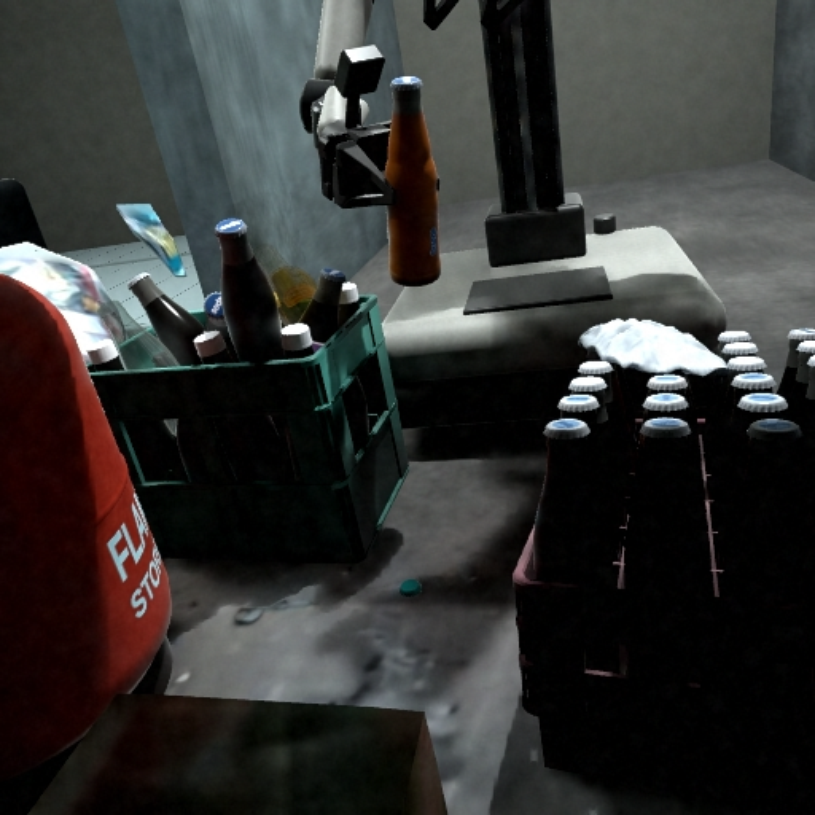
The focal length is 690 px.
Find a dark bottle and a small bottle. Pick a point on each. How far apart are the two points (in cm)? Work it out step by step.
Dark bottle: pixel (575, 529), depth ≈ 45.5 cm
Small bottle: pixel (258, 341), depth ≈ 70.2 cm
Difference in the image plane ≈ 30.2 cm
Depth difference = 70.2 - 45.5 = 24.7 cm
Total distance = sqrt(difference in the image plane^2 + depth difference^2) = sqrt(30.2^2 + 24.7^2) = 39.0 cm
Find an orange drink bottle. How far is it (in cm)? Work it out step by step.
Position in the image: (409, 242)
Opposite edges: (407, 90), (415, 286)
Span in pixels = sqrt((415 - 407)^2 + (286 - 90)^2) = 196 px
Real span ≈ 18.8 cm
Distance from the camera = focal length * real span / span in pixels = 690 * 18.8 / 196 = 66.2 cm
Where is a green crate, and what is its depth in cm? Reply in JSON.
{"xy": [333, 530], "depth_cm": 78.7}
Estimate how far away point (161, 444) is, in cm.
83.5
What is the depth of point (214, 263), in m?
1.496
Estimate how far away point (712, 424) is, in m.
0.659
